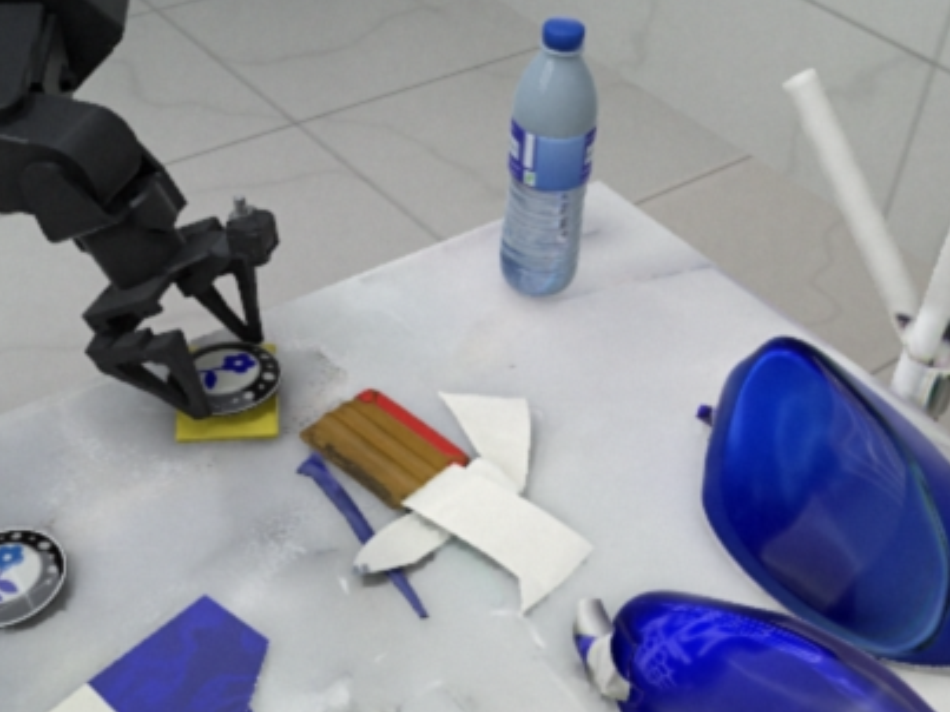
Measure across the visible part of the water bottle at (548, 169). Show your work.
True span ≈ 6.2 cm
Endpoints: (507, 165), (589, 174)
Apparent span = √((589 − 507)² + (174 − 165)²) = 82 px
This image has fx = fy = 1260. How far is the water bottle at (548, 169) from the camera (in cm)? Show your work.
Distance from the camera = focal length × true span ÷ apparent span = 1260 × 6.2 ÷ 82 = 95.3 cm
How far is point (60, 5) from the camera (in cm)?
89.7
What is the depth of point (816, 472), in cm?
79.7
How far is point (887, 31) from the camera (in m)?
2.23
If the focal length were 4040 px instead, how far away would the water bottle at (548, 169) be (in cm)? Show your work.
Distance from the camera = focal length × true span ÷ apparent span = 4040 × 6.2 ÷ 82 = 305.5 cm
